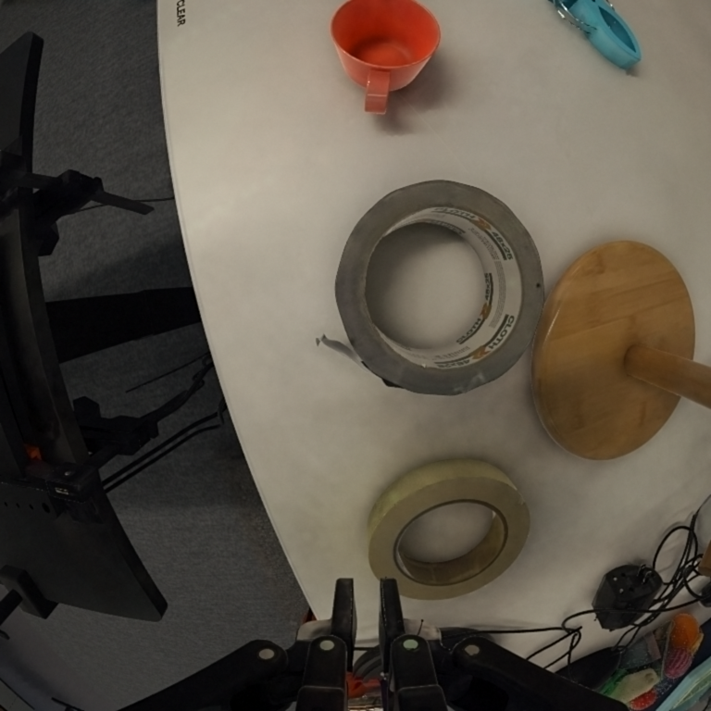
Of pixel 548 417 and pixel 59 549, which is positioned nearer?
pixel 548 417

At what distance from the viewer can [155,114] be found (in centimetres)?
80.8

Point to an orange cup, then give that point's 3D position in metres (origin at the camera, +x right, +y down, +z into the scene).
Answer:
(406, 28), at (0.031, -0.196, 0.157)

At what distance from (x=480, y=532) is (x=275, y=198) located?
10.78 inches

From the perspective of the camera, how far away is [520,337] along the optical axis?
0.168 m

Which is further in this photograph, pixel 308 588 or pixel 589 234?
pixel 308 588

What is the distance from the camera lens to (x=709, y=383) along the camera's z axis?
0.427 feet

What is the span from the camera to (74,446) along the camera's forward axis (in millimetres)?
229

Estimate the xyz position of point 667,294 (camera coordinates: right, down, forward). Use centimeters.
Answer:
(22.7, -4.4, 19.8)

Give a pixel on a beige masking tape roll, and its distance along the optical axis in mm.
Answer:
(405, 493), 214 mm

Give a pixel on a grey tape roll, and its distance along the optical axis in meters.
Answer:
[489,348], 0.174 meters

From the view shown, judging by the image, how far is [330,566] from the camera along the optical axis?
25.3 centimetres

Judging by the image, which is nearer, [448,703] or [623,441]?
[448,703]

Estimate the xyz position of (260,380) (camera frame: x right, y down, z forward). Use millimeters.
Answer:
(-58, 16, 221)

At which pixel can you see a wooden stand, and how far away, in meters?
[617, 353], 0.206 meters

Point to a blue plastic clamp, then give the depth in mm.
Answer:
(616,42), 149 mm

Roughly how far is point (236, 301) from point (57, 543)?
1.034ft

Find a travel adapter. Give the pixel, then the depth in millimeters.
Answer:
[632,580], 245 millimeters

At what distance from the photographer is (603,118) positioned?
7.28 inches

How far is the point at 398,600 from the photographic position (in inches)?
4.48

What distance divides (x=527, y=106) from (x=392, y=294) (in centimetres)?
16.0

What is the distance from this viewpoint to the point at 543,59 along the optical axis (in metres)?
0.176

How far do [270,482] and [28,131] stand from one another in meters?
0.359
